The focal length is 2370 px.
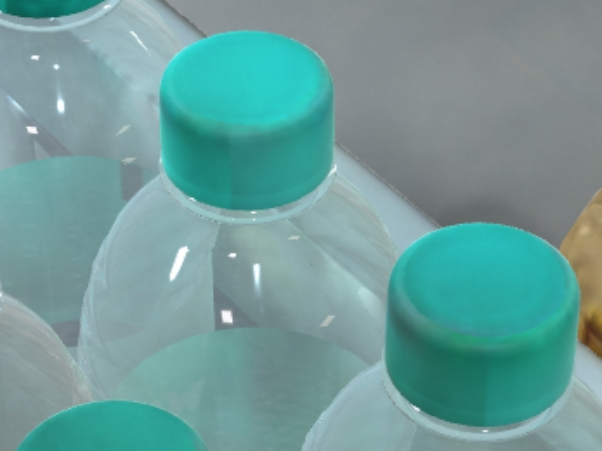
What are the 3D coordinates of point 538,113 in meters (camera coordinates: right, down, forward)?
(0.075, -0.035, 0.743)

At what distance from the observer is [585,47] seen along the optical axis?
76.9 cm

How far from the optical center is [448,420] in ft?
1.23

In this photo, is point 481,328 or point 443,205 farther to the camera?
point 443,205

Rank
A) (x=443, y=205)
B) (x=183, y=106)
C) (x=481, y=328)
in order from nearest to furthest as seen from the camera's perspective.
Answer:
1. (x=481, y=328)
2. (x=183, y=106)
3. (x=443, y=205)

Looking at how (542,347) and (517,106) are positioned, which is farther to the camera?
(517,106)

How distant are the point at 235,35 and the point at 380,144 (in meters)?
0.31

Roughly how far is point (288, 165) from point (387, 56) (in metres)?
0.36

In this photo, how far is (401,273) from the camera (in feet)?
1.23

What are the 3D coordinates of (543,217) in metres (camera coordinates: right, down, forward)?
(0.072, -0.002, 0.706)

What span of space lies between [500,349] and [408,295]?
0.058 ft

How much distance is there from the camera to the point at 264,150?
404 millimetres

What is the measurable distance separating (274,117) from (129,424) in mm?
75

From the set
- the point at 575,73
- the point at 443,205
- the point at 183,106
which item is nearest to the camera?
the point at 183,106

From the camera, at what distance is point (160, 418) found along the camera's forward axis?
35.2 cm

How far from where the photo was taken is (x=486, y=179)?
71.9 cm

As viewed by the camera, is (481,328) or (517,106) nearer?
(481,328)

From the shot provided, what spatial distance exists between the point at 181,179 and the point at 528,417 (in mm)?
79

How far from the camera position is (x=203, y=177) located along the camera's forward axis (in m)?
0.41

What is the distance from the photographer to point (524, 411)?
37.4 cm

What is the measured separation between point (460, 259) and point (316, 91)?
1.92 inches

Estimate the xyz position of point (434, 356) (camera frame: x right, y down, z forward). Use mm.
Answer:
(21, 20, 367)

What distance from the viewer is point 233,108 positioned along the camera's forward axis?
406 millimetres
